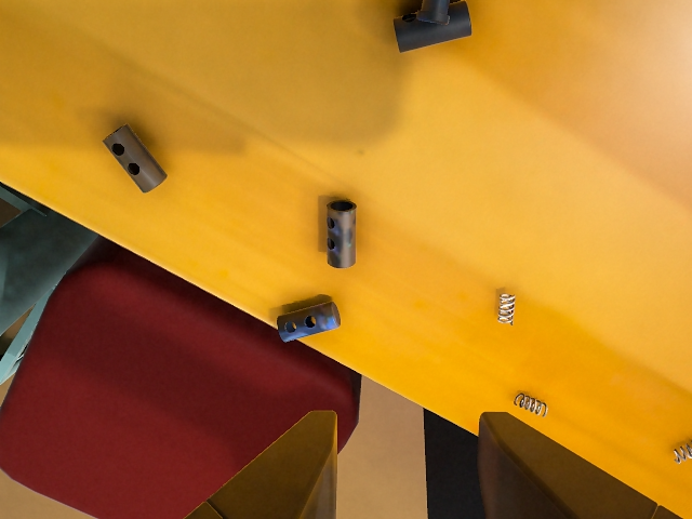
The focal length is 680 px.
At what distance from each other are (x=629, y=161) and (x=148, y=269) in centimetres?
35.5

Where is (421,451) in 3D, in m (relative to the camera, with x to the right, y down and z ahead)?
(0.099, 0.253, 0.898)

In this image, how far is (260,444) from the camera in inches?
20.15

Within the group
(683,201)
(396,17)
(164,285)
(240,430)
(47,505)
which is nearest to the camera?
(396,17)

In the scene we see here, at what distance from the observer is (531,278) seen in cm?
20.3

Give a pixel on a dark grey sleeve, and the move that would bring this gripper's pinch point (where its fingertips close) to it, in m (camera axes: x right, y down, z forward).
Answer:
(428, 35), offset (0.010, -0.083, 0.057)

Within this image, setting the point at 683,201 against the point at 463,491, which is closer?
the point at 683,201

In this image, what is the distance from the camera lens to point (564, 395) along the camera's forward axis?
0.223 metres

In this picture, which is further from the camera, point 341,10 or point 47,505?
point 47,505

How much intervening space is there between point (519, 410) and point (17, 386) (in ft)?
1.339

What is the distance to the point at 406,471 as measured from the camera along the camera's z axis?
3.009 feet

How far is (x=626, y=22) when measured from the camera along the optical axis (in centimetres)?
16.8

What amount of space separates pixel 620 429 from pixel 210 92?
170mm

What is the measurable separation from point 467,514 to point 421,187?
0.344 metres

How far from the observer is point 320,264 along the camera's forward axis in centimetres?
20.6

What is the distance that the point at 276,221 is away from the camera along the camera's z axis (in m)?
0.201

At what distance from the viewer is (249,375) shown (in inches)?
18.95

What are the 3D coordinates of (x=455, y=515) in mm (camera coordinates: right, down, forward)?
(78, 181, 482)
